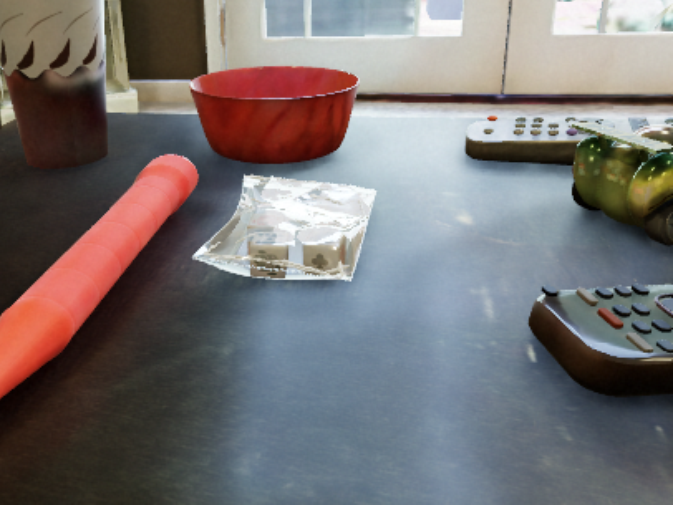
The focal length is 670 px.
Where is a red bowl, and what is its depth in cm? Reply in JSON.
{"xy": [307, 118], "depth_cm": 42.3}
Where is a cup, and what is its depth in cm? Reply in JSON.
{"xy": [30, 7], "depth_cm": 41.2}
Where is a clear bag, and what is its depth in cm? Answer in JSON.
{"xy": [256, 245], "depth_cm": 29.2}
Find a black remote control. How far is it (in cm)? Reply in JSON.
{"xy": [599, 356], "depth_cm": 20.9}
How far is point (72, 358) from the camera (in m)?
0.250
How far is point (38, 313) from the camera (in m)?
0.235
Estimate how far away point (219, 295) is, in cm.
28.9
